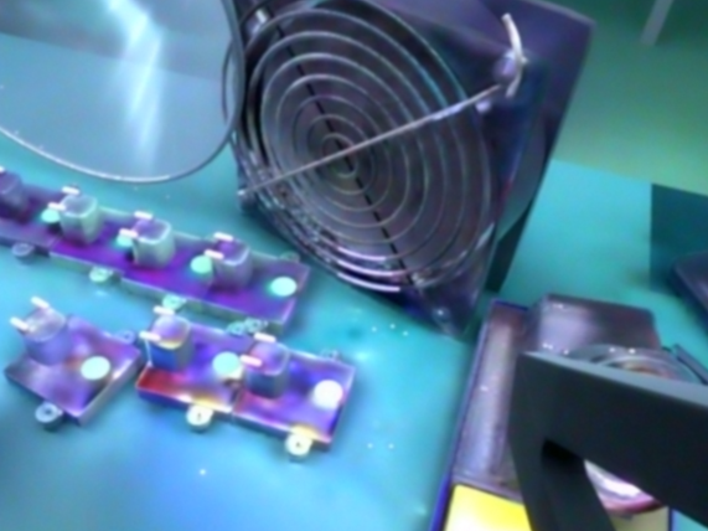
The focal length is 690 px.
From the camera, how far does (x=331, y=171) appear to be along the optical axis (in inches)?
10.49

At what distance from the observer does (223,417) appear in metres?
0.24

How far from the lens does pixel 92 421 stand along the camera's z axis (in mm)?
241

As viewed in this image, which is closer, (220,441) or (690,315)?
(220,441)

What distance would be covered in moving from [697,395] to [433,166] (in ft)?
0.65

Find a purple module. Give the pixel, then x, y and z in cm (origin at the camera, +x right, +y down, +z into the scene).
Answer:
[275, 383], at (-2.8, 4.1, 23.9)

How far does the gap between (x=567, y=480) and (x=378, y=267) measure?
0.21 m

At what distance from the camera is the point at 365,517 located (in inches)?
8.86

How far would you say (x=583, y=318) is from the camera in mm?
252

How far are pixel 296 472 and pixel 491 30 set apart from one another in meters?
0.16

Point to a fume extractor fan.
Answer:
[451, 151]

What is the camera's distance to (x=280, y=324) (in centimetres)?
27.2

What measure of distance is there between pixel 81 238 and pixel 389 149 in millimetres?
141

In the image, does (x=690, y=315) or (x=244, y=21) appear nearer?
(x=244, y=21)

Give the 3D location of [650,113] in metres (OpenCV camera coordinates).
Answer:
(0.747, -0.382, 1.838)

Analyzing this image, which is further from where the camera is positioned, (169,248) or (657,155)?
(657,155)

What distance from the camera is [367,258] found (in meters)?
0.28

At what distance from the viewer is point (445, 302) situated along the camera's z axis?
0.902 ft

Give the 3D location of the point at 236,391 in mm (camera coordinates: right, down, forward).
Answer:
(-43, 46, 247)
